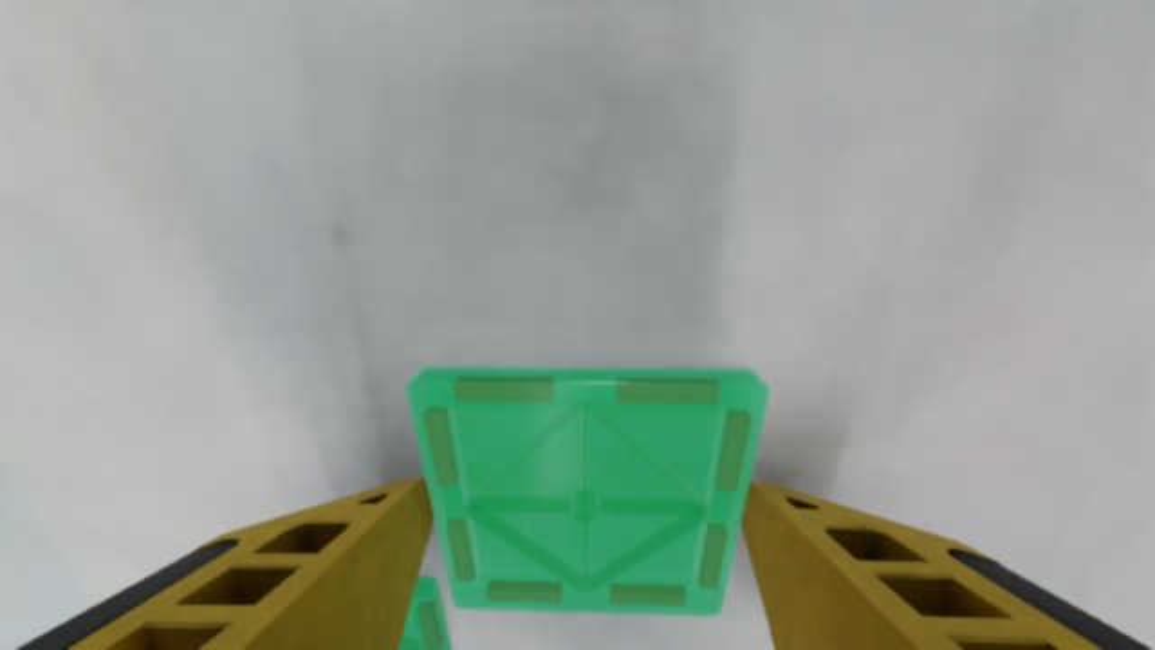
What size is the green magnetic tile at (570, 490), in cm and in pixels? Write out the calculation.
Real span: about 7.4 cm
Endpoints: (428, 489), (747, 492)
Span in pixels = sqrt((747 - 428)^2 + (492 - 489)^2) = 319 px
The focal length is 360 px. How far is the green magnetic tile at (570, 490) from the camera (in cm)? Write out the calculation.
Distance = focal length * real span / span in pixels = 360 * 7.4 / 319 = 8.4 cm
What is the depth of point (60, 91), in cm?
6.5
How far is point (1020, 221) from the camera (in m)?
0.068
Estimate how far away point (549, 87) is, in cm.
6.2
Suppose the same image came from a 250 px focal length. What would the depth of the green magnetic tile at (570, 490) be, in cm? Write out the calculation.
Distance = focal length * real span / span in pixels = 250 * 7.4 / 319 = 5.8 cm
